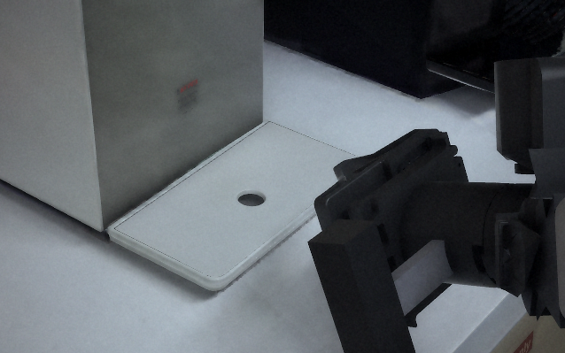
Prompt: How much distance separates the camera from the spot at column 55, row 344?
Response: approx. 28.6 in

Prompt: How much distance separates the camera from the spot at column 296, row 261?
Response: approx. 31.4 in

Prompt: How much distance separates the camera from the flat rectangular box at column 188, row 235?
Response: approx. 30.8 in

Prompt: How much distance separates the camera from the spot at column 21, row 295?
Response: approx. 30.2 in

